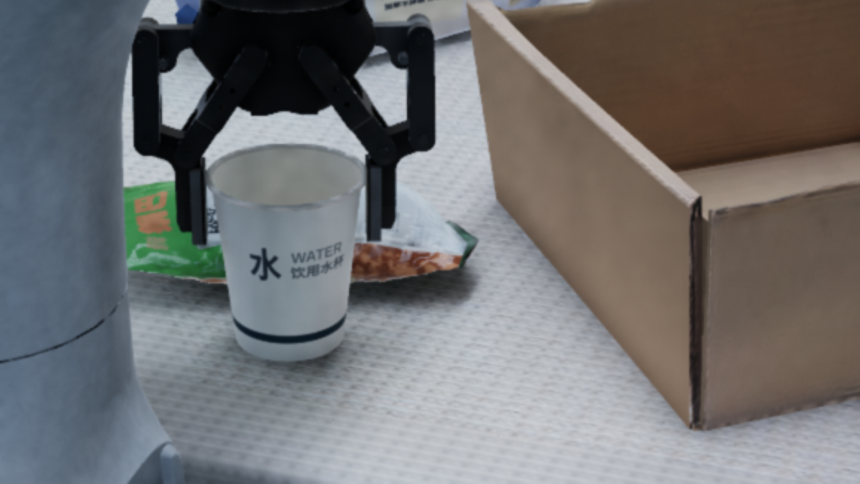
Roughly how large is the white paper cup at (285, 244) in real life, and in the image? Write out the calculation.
True size ≈ 10.5 cm
Opposite edges: (285, 142), (285, 361)
Size in the image = 361 − 142 = 219 px
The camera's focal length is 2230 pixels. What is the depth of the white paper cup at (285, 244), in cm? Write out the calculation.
Depth = focal length × true size / size in the image = 2230 × 10.5 / 219 = 106.9 cm
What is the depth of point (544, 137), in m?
1.099
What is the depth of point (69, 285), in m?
0.743
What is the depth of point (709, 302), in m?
0.966
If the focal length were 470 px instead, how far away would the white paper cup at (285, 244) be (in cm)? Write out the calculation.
Depth = focal length × true size / size in the image = 470 × 10.5 / 219 = 22.5 cm
